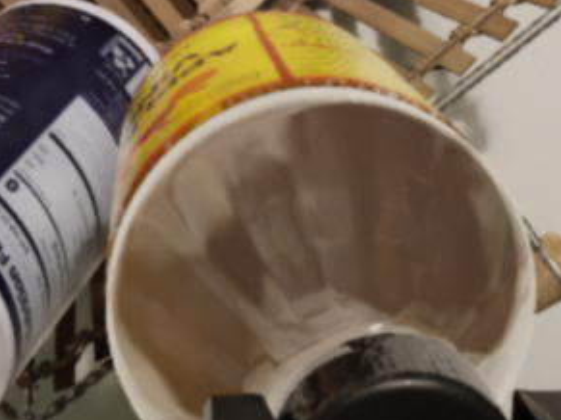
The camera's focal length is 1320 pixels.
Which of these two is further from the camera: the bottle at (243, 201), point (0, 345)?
point (0, 345)

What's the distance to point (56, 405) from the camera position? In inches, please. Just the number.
17.6

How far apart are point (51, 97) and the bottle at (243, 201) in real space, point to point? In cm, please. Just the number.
22.1

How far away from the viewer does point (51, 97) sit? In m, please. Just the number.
0.397

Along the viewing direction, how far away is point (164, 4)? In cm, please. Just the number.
50.4

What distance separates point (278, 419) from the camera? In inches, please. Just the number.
6.3

